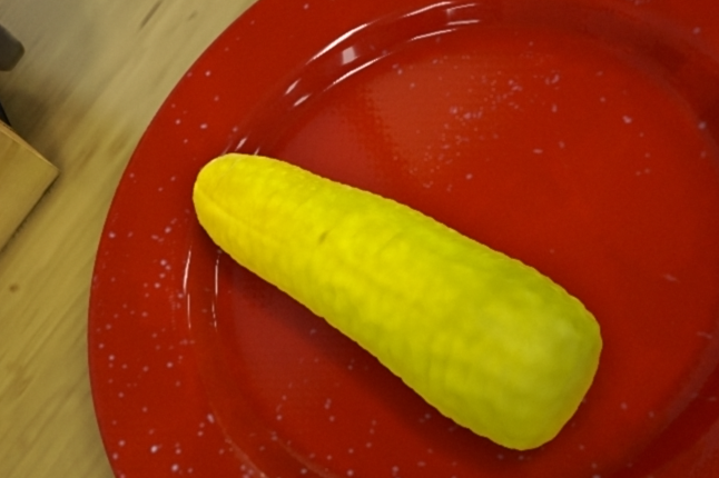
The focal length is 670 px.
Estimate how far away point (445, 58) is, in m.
0.249
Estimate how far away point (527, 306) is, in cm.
15.7
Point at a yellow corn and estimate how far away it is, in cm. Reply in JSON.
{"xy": [471, 302], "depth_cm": 16.2}
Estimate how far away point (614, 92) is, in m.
0.214
